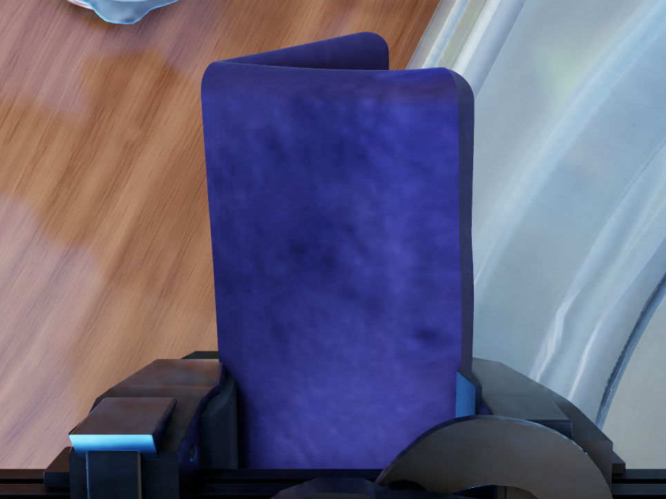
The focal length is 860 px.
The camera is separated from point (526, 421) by 10.2 cm.
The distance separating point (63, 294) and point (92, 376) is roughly 2.9 cm.
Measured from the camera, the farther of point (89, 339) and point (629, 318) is point (89, 339).
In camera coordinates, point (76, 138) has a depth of 26.3 cm.
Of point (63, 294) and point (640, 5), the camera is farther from point (63, 294).
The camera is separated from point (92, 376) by 28.0 cm.
